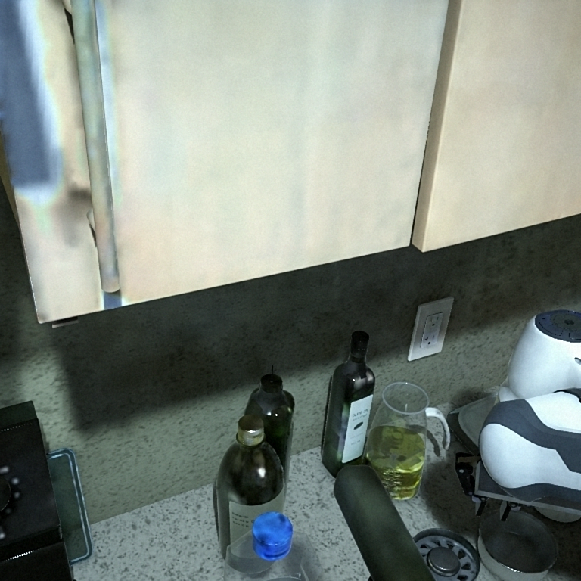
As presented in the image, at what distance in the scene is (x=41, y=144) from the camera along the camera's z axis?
0.408m

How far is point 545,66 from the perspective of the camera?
0.549m

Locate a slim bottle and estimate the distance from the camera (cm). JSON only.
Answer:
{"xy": [346, 449], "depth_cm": 108.8}

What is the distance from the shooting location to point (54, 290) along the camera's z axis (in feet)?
1.514

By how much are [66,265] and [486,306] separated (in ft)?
2.930

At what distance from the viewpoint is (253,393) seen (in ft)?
3.225

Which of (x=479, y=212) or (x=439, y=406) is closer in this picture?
(x=479, y=212)

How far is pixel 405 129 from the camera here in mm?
524

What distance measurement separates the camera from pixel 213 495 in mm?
1086

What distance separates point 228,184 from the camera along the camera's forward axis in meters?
0.479

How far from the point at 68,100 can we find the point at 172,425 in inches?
26.57

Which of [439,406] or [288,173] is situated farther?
[439,406]

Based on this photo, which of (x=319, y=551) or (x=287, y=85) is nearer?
(x=287, y=85)

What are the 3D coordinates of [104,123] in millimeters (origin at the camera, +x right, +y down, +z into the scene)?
(-103, -92, 381)

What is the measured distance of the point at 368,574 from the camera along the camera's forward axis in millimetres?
986

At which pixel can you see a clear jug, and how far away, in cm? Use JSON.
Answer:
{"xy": [404, 458], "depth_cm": 104.7}

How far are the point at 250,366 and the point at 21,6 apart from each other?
2.305 feet

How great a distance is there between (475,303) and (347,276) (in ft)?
0.968

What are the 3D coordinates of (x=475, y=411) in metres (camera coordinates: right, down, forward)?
(0.342, 0.223, 1.272)
